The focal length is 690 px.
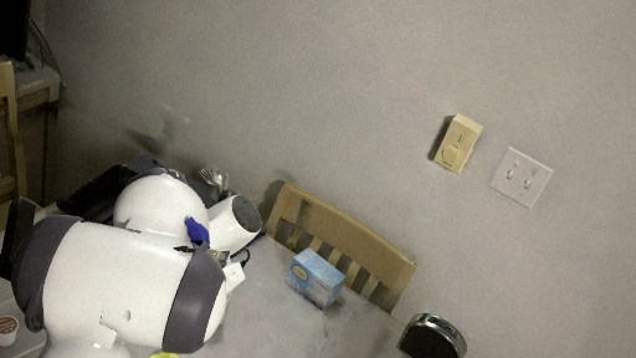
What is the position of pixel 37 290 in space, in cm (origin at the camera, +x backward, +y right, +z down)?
(-66.4, -27.0, 10.7)

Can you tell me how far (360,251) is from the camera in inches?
71.67

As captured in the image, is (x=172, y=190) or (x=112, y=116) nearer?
(x=172, y=190)

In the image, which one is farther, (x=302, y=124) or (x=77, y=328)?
(x=302, y=124)

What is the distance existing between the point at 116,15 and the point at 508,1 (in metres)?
1.16

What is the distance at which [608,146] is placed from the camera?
1449mm

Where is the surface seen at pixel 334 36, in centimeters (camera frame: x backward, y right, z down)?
(-167.7, 4.1, -34.6)

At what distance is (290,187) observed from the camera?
1.85 m

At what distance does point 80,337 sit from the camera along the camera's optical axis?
66.4cm

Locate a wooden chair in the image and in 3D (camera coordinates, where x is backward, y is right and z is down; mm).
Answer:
[304, 208], at (-1852, -35, 78)

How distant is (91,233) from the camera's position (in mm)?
692

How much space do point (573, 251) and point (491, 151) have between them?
11.74 inches

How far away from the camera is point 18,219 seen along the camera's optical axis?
1162mm

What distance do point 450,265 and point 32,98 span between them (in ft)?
4.58

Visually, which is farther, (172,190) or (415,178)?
(415,178)

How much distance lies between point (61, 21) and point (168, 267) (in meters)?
1.71

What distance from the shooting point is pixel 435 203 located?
5.656 feet

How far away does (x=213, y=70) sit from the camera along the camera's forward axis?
1.92m
